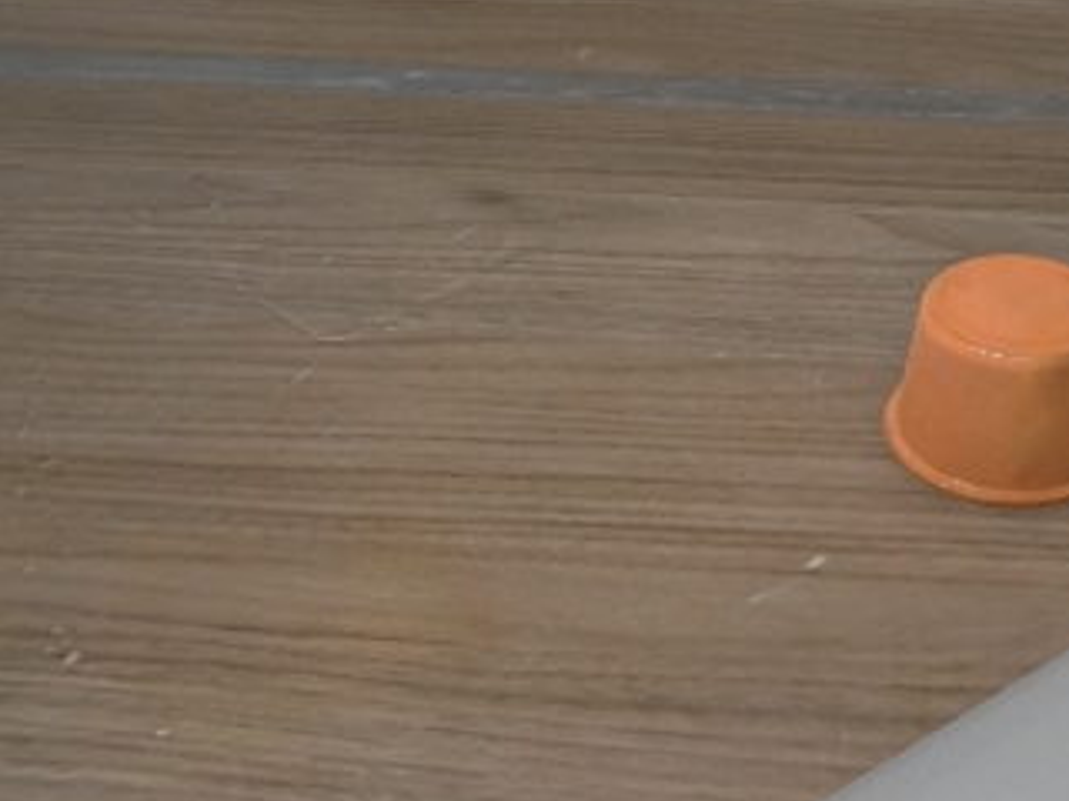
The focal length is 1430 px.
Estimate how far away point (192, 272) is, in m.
0.428
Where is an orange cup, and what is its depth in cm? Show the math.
Pixel: (1027, 438)
Edges: (1003, 254), (1003, 507)
Span in the image = 507 - 254 = 253 px
Real span ≈ 6.4 cm
Depth = focal length × real span / span in the image = 1430 × 6.4 / 253 = 36.2 cm
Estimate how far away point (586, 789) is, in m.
0.288
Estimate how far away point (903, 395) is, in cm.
36.1
